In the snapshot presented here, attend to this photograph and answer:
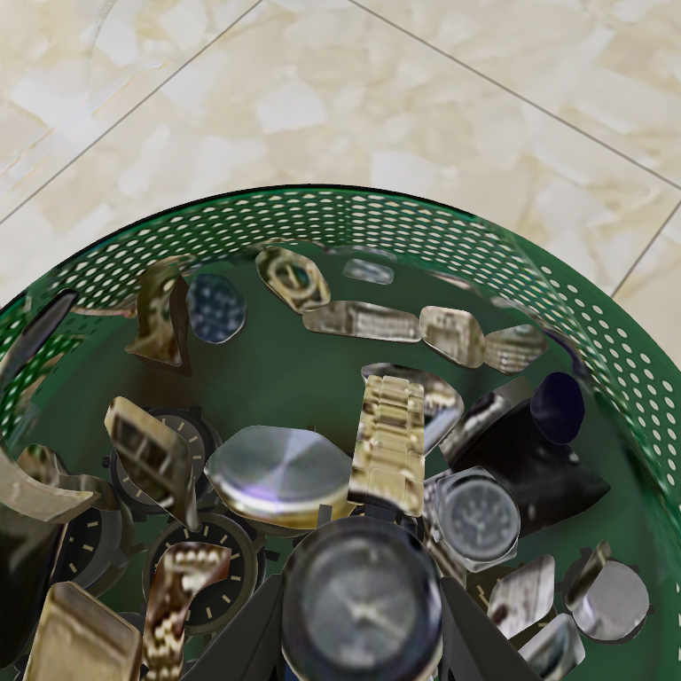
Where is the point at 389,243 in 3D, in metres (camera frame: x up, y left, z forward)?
(0.037, -0.019, 0.208)

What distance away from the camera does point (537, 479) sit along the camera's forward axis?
18.0 centimetres

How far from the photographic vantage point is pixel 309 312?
0.21 m

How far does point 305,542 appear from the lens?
0.10 m

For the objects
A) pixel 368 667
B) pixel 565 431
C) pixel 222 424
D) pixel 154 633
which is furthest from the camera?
pixel 222 424

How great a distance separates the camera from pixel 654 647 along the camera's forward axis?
171 millimetres

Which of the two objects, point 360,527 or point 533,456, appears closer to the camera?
point 360,527

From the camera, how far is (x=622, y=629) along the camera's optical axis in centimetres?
16.5

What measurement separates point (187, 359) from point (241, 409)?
28 mm

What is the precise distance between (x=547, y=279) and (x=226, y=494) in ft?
0.38

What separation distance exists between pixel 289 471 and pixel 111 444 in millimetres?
75

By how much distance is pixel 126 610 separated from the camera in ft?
0.59

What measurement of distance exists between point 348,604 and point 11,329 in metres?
0.13

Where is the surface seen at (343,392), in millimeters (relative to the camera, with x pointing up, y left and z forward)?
(-19, -1, 203)

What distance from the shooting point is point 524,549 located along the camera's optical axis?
0.597 ft

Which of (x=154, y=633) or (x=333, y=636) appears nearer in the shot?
(x=333, y=636)

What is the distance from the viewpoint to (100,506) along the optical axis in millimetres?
157
